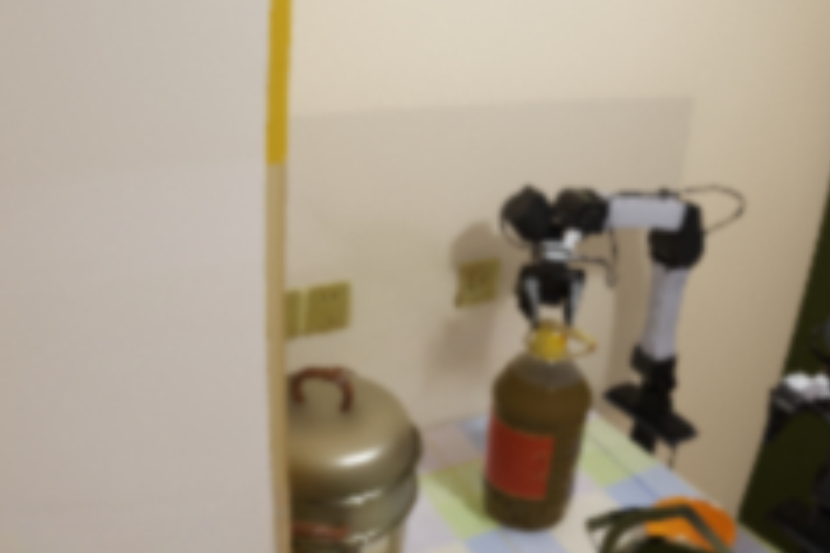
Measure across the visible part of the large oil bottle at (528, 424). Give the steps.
True size ≈ 14.5 cm
Edges: (490, 420), (584, 431)
Apparent size = √((584 − 490)² + (431 − 420)²) = 95 px
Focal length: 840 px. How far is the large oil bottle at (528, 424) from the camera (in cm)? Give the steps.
Depth = focal length × true size / apparent size = 840 × 14.5 / 95 = 128.2 cm
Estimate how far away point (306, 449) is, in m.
1.031
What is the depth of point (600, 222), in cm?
135.3
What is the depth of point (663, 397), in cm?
163.1
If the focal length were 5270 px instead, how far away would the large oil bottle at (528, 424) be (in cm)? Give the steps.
Depth = focal length × true size / apparent size = 5270 × 14.5 / 95 = 804.4 cm
